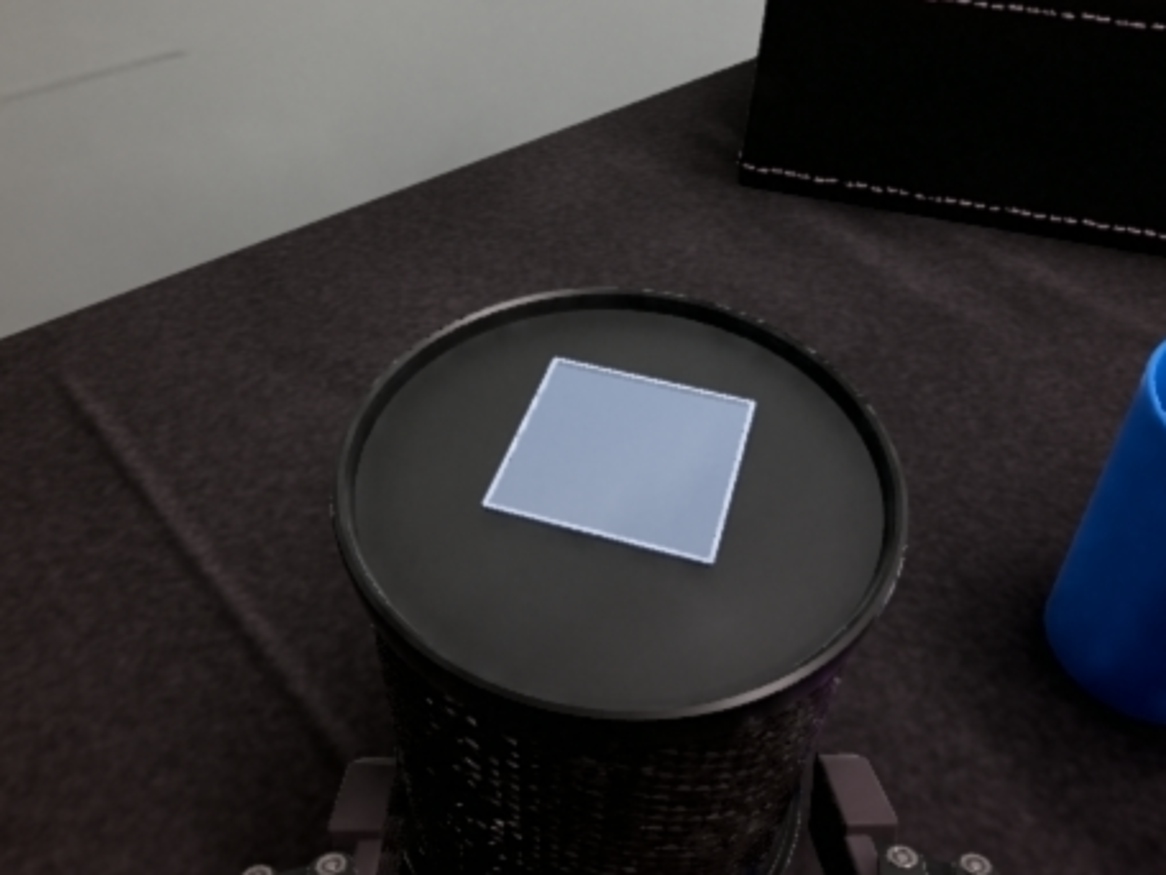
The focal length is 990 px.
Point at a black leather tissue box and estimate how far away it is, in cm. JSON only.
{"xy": [1031, 154], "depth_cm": 36.6}
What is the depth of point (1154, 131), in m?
0.349
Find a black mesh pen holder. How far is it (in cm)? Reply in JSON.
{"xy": [494, 512], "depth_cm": 14.5}
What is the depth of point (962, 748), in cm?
23.5
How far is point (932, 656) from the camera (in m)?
0.252
